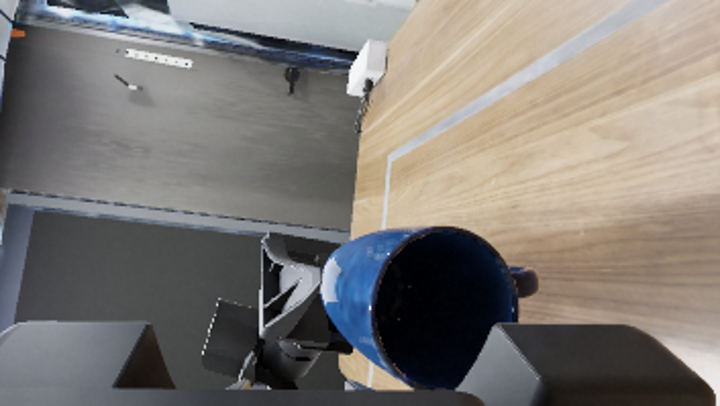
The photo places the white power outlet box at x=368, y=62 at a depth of 870 millimetres.
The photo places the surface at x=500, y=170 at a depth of 471 millimetres.
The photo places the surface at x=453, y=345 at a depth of 251 millimetres.
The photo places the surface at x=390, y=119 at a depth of 821 millimetres.
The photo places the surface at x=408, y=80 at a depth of 755 millimetres.
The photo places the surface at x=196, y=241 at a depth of 1911 millimetres.
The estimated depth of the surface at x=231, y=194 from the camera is 1976 millimetres.
